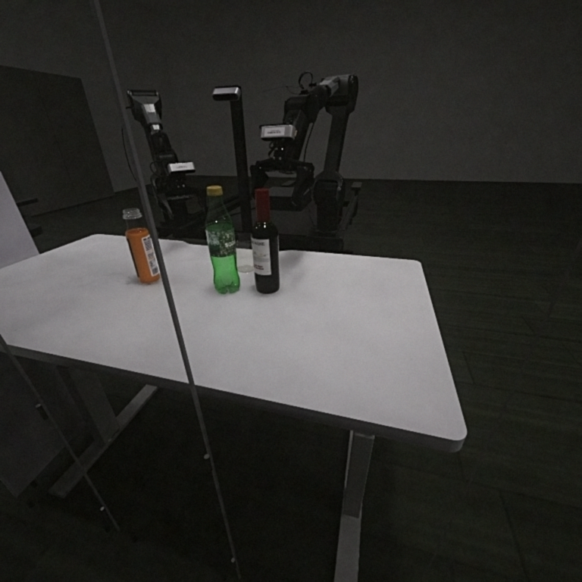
**Question:** Which has more distance from the camera: pixel [549, 499] or the green soda bottle at [220, 220]?
**Answer:** pixel [549, 499]

**Question:** Work out whether pixel [157, 100] or pixel [482, 371] is the more distant one.
**Answer:** pixel [482, 371]

**Question:** I wonder if the orange juice bottle at [135, 242] is further away from the camera than pixel [176, 328].
**Answer:** yes

